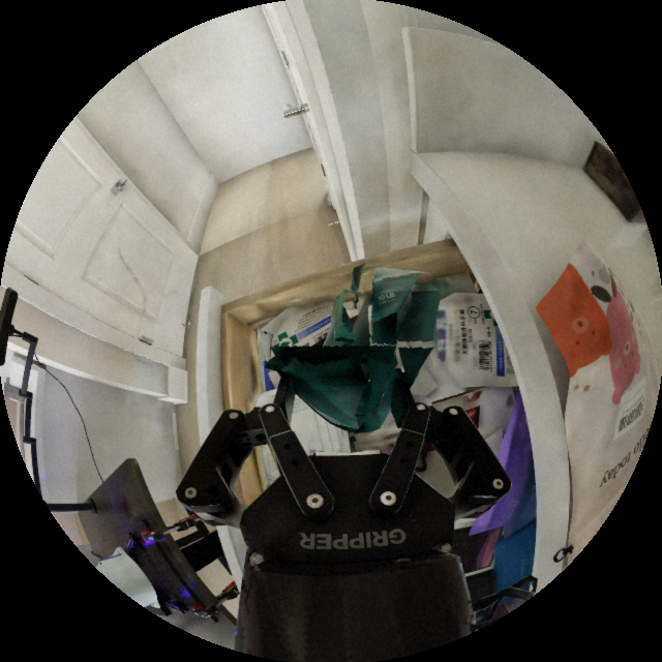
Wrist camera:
### What is the depth value of the green folded exercise band @ [396, 304]? Tell me briefly.
Approximately 13.0 cm.

### 20 cm: is the point at [462, 470] farther than that from the camera? Reply YES or NO.
NO

### Which is nearest the camera out of the point at [298, 269] and the point at [432, 397]? Answer in a sentence.
The point at [432, 397] is closest.

### Which has more distance from the camera: the point at [196, 417] or the point at [205, 336]? Answer in a sentence.
The more distant is the point at [196, 417].

### How far is the point at [318, 250] from where the picture was taken? Answer in a sentence.
The point at [318, 250] sits about 136.5 cm away.

### If I'm looking through this camera, how far away is the point at [175, 302]? Tell me briefly.
Close to 129.0 cm.

